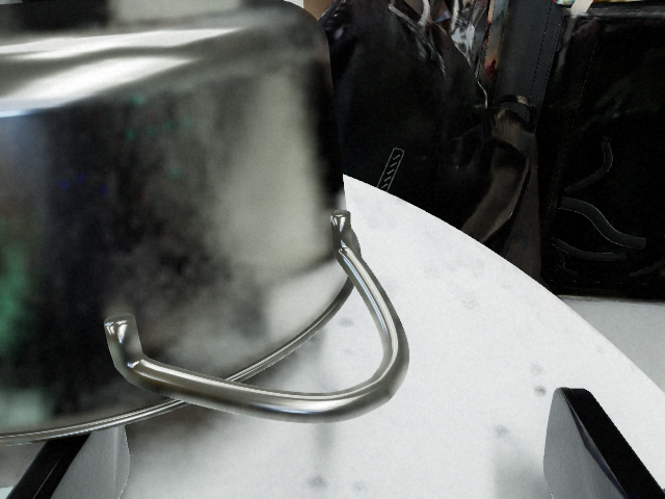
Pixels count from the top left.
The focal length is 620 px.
Operator: Quick one: depth of the point at column 323, row 53, in cm? Reply in plain English.
Robot: Around 12.6 centimeters.
Operator: Camera distance of the point at column 434, row 384, in cm? Reply in plain English.
Robot: Maybe 15.3 centimeters.
Operator: What margin of depth does the point at column 343, row 152 have over the point at column 423, row 494, in cm? Reply in plain English.
Robot: The point at column 343, row 152 sits 60.7 centimeters further back.
